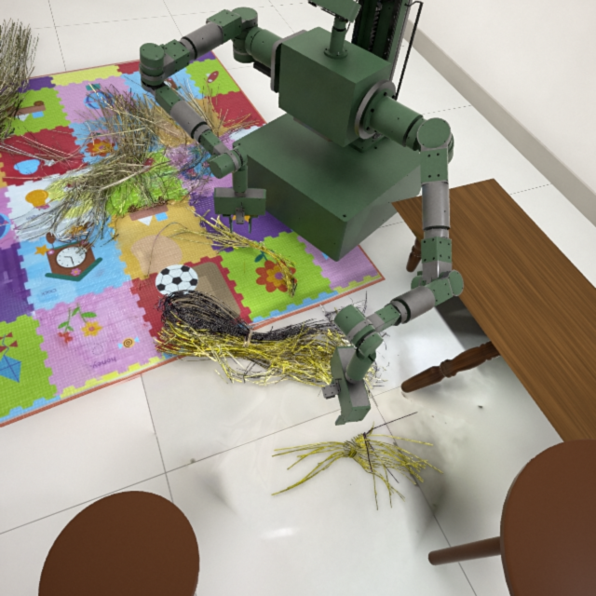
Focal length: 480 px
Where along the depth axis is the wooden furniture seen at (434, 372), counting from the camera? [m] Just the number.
1.33
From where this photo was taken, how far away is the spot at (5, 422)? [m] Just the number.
1.25
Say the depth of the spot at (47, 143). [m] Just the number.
1.91
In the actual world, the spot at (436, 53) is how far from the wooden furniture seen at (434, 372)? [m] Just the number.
1.91
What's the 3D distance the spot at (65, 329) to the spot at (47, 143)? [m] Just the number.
0.91
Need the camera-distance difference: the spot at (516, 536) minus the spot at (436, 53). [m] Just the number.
-1.71
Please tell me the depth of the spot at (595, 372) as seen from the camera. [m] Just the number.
1.17
